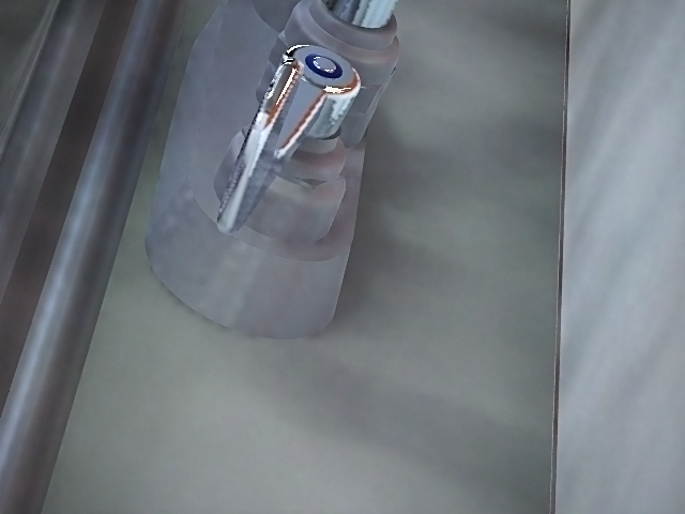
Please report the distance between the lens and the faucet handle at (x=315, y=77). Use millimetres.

668

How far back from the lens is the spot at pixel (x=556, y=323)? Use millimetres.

748

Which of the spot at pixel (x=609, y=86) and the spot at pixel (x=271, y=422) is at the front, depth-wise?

spot at pixel (x=271, y=422)

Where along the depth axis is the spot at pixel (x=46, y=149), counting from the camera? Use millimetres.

715

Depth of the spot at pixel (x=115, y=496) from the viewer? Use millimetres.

618

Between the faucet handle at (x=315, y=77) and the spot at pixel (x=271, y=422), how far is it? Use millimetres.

85

